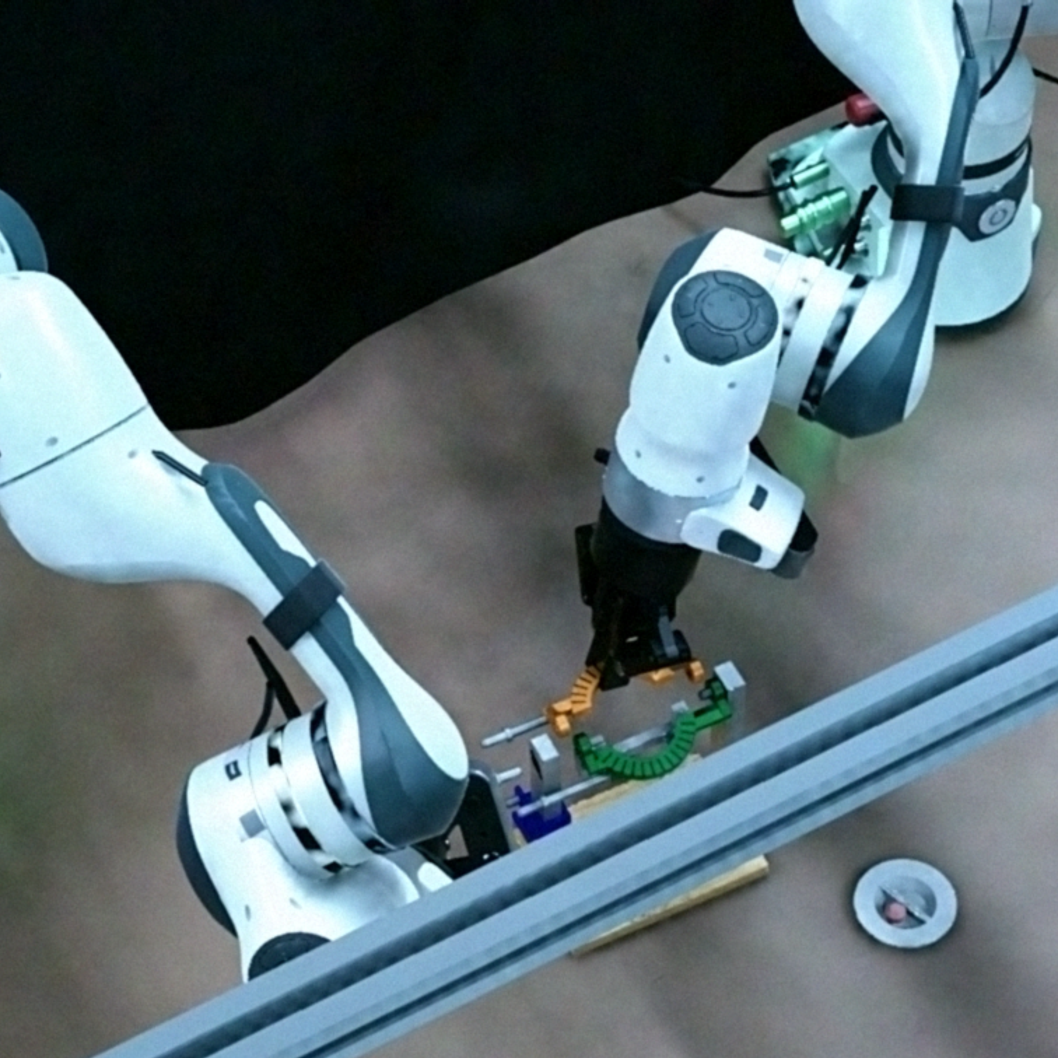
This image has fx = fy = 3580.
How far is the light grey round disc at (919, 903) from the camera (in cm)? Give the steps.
True size ≈ 7.5 cm
Endpoints: (853, 903), (956, 903)
Size in the image = 956 - 853 = 103 px
Depth = focal length * true size / size in the image = 3580 * 7.5 / 103 = 260.7 cm
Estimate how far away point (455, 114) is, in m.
2.845
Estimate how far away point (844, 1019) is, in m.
2.567
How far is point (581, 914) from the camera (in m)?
1.238
